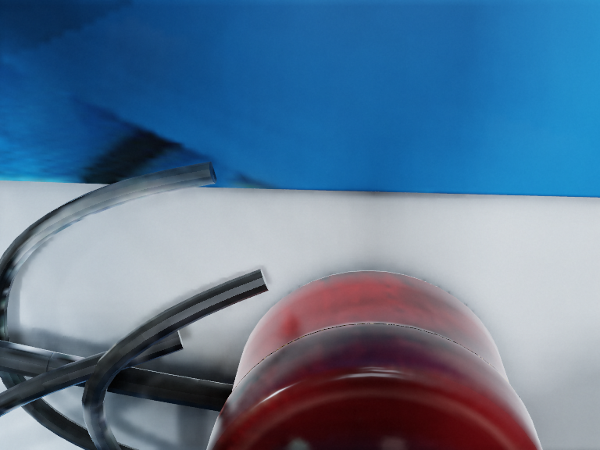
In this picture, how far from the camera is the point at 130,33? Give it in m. Roughly 0.103m
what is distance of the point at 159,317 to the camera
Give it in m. Roughly 0.116m
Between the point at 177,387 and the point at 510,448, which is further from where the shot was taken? The point at 177,387
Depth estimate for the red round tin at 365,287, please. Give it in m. Roughly 0.111m
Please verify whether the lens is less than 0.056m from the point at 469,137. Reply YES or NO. NO
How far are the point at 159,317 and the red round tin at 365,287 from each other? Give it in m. Roughly 0.038m
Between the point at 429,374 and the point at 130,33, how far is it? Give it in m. Roughly 0.071m
